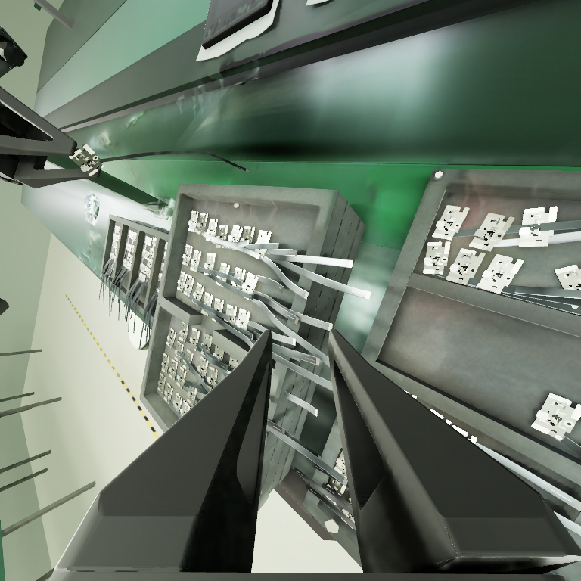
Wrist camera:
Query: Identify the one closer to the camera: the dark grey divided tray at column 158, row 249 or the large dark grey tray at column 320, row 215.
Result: the large dark grey tray
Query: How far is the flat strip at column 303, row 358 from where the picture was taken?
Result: around 21.0 cm
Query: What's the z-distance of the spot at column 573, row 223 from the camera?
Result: around 18.2 cm
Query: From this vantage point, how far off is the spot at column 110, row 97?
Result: around 93.7 cm
